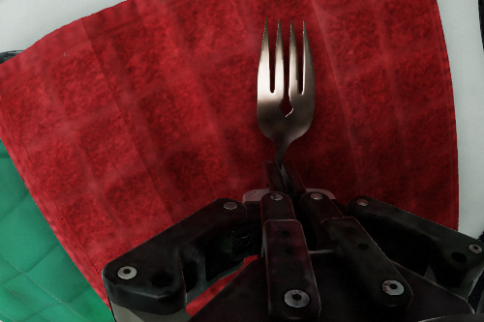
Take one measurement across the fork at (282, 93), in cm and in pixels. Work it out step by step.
Physical span ≈ 2.6 cm
Endpoints: (256, 93), (314, 93)
Span in pixels = 314 − 256 = 58 px
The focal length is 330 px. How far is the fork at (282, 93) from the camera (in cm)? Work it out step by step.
Distance = focal length × physical span / span in pixels = 330 × 2.6 / 58 = 14.8 cm
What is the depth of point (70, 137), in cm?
15.5
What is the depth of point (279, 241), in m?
0.091
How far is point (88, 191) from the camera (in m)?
0.165
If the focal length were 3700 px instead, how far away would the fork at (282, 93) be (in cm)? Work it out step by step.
Distance = focal length × physical span / span in pixels = 3700 × 2.6 / 58 = 165.9 cm
